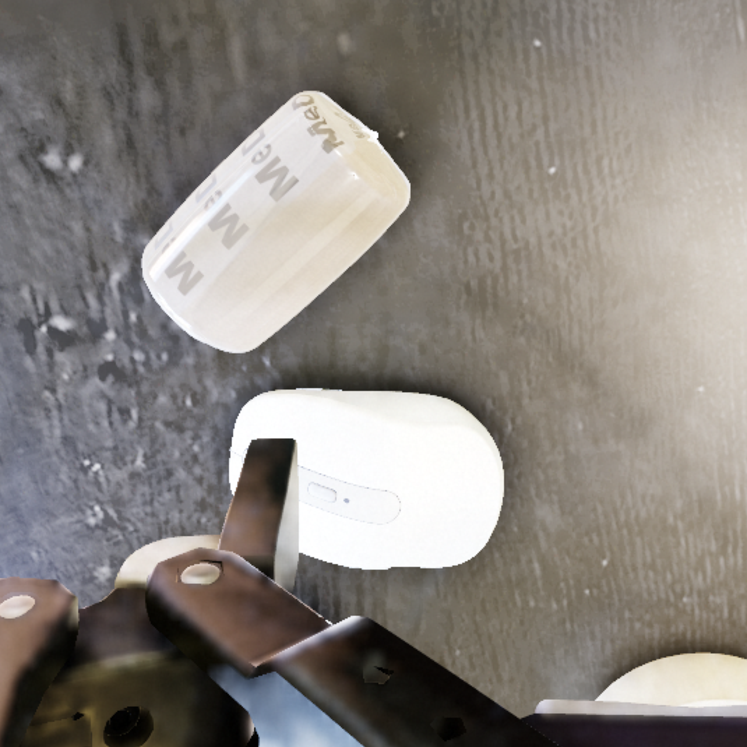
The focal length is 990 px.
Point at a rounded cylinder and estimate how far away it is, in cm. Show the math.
Position in the image: (310, 176)
Edges: (173, 320), (374, 131)
Span in the image = √((374 − 173)² + (320 − 131)²) = 276 px
True span ≈ 8.5 cm
Distance from the camera = focal length × true span ÷ span in the image = 990 × 8.5 ÷ 276 = 30.5 cm
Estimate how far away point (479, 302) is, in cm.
34.9
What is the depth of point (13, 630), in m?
0.099
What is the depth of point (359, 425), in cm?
33.4
